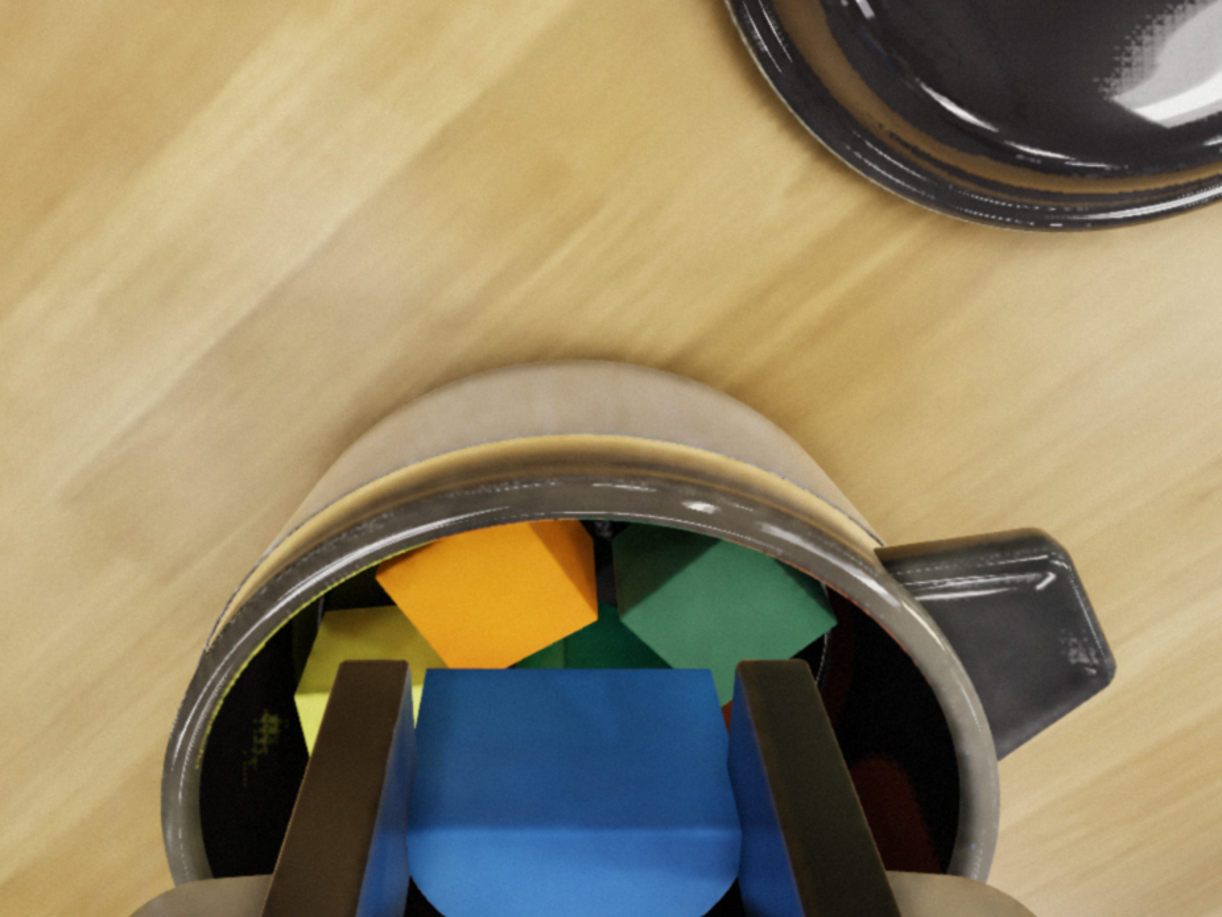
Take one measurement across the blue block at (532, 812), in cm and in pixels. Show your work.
Physical size ≈ 3.4 cm
Edge pixels: (409, 812), (737, 814)
Size in the image = √((737 - 409)² + (814 - 812)²) = 328 px
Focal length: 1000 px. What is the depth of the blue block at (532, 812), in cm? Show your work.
Depth = focal length × physical size / size in the image = 1000 × 3.4 / 328 = 10.4 cm
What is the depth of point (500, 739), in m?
0.114
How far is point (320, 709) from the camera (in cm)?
17.0
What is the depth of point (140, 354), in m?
0.178
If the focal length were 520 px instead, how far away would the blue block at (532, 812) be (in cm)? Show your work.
Depth = focal length × physical size / size in the image = 520 × 3.4 / 328 = 5.4 cm
